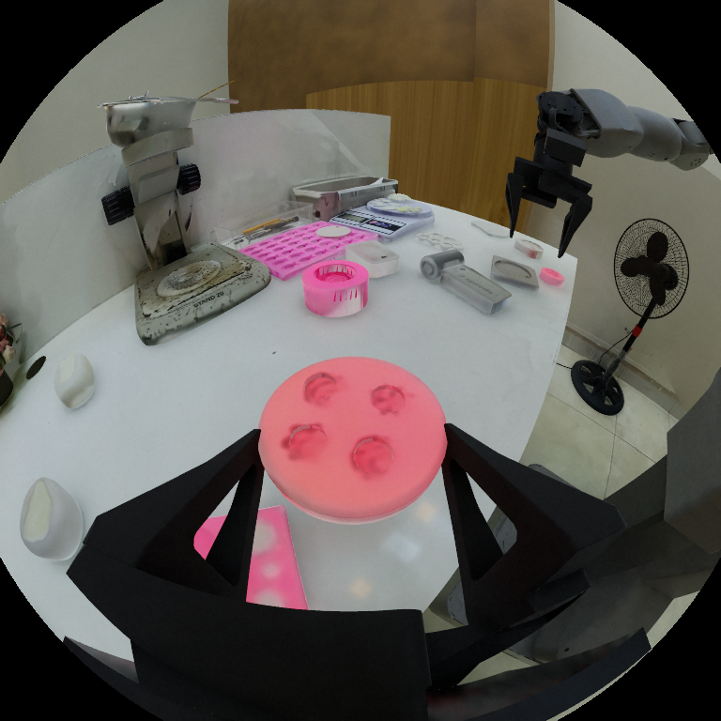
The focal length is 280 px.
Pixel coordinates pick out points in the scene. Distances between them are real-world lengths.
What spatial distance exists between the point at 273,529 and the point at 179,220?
47.5cm

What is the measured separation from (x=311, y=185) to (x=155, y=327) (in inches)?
19.98

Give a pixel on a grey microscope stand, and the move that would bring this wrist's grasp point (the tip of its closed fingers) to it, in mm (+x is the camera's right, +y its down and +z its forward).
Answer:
(174,297), offset (-239, -115, 195)

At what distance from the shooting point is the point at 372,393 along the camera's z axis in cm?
12.4

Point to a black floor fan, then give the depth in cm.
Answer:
(601, 381), 116.9 cm

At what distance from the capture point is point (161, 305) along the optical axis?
0.294 meters

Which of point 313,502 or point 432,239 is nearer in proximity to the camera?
point 313,502

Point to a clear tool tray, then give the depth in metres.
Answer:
[298, 216], 0.493 metres

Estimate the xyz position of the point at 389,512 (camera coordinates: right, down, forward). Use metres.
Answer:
(0.010, 0.051, 0.086)

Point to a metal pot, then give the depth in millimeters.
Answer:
[158, 119], 165 millimeters

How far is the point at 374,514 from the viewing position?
8.4cm

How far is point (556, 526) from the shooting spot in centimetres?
4.0

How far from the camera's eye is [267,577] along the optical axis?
4.39 inches

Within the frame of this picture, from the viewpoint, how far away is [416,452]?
10.1 centimetres

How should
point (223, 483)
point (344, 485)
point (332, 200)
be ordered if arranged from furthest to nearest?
point (332, 200) > point (344, 485) > point (223, 483)

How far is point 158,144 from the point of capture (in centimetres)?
18.3

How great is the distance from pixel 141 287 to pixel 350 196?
17.26 inches

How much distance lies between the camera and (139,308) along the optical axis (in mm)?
293

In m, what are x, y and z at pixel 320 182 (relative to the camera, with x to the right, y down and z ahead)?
(-0.098, -0.436, 0.595)

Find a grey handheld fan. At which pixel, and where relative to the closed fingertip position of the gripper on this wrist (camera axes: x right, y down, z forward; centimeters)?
(449, 271), offset (12.0, -14.9, 23.6)

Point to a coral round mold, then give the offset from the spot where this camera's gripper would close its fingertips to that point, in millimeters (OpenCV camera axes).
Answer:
[389, 419], offset (15, -9, 0)

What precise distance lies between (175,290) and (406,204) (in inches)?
19.70

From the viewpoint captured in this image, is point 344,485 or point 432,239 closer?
point 344,485
